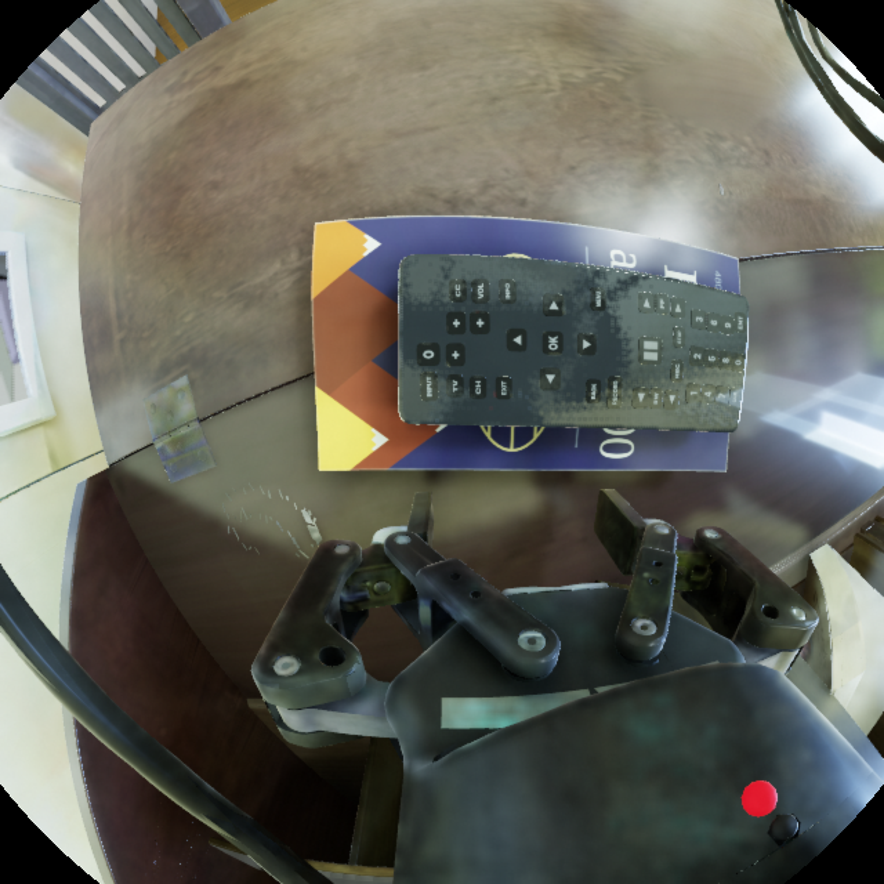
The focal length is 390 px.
How far are the fingers' ends from the spot at pixel (191, 105)? In inches, please. Roughly 13.4 in.
how much do we shift the wrist sideways to center the fingers on the spot at pixel (743, 536)
In inches, please. About 6.8 in right, I think.
The spot at pixel (297, 49): how far above or below the gripper axis, as the wrist camera sees it? In inches, please. That's 11.3 in up, gripper frame.
What is the lateral distance, with direction, from the gripper tips to the spot at pixel (297, 49)? In inches, please. That's 5.1 in left.
Along the approach direction, how far is the spot at pixel (297, 49) past the fingertips? In inches, please. Approx. 2.2 in.
